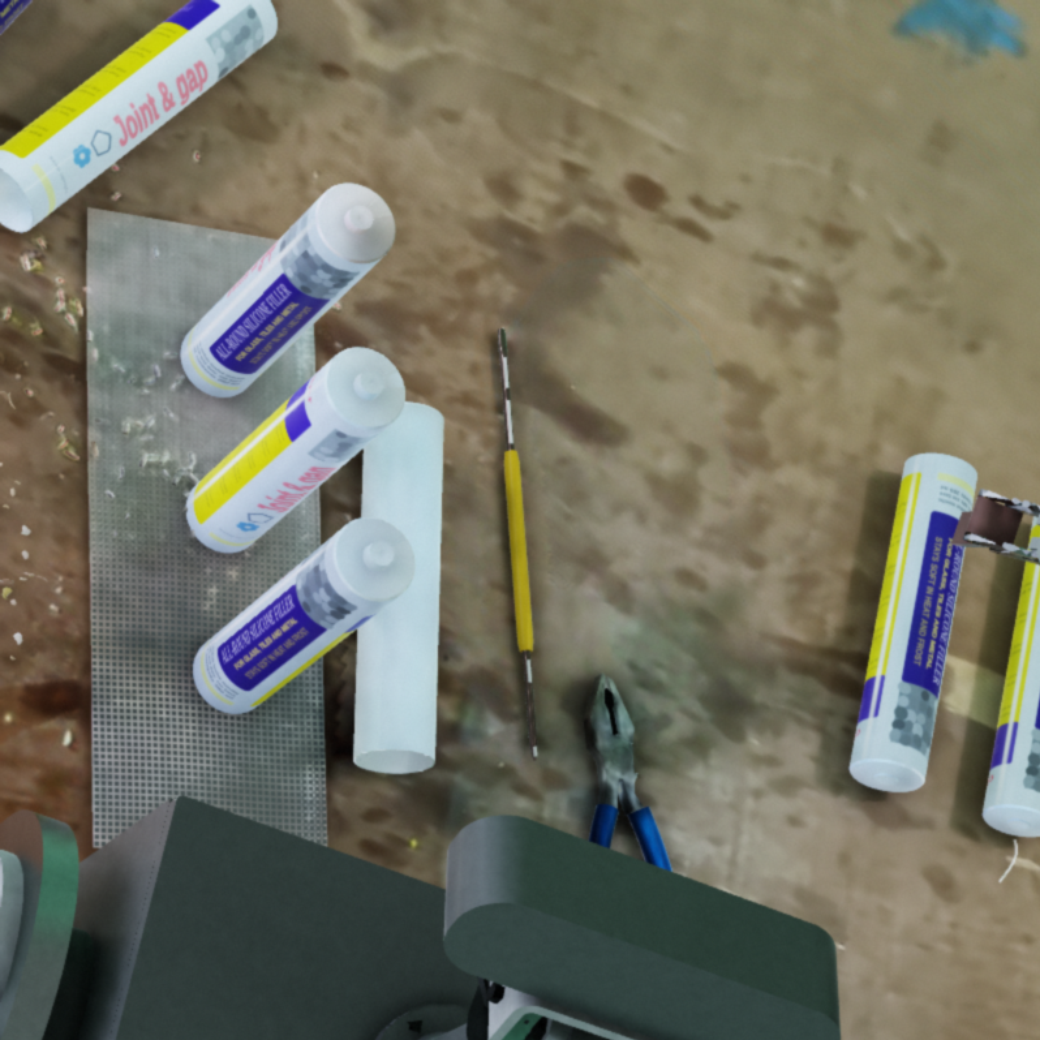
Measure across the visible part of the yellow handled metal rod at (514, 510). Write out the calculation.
Physical size ≈ 27.4 cm
Endpoints: (501, 328), (534, 760)
Size in pixels = √((534 − 501)² + (760 − 328)²) = 433 px
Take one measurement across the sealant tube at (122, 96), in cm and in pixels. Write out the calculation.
Physical size ≈ 4.7 cm
Endpoints: (101, 69), (151, 132)
Size in pixels = √((151 − 101)² + (132 − 69)²) = 80 px
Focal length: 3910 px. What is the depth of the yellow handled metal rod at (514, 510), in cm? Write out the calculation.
Depth = focal length × physical size / size in pixels = 3910 × 27.4 / 433 = 247.4 cm
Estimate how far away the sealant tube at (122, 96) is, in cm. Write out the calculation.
Depth = focal length × physical size / size in pixels = 3910 × 4.7 / 80 = 229.7 cm
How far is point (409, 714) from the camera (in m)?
2.25
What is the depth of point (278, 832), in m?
1.54
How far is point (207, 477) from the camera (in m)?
2.25
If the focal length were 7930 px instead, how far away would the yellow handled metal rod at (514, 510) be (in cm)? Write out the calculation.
Depth = focal length × physical size / size in pixels = 7930 × 27.4 / 433 = 501.8 cm
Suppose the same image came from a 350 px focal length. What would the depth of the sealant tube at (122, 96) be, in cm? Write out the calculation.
Depth = focal length × physical size / size in pixels = 350 × 4.7 / 80 = 20.6 cm
